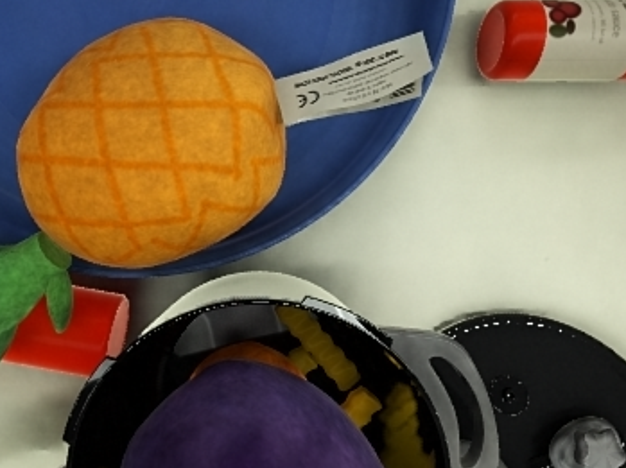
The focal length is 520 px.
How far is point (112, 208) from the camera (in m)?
0.15
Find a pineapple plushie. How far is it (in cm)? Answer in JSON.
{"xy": [196, 167], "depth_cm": 15.3}
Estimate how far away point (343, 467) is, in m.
0.10
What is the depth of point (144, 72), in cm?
15.9
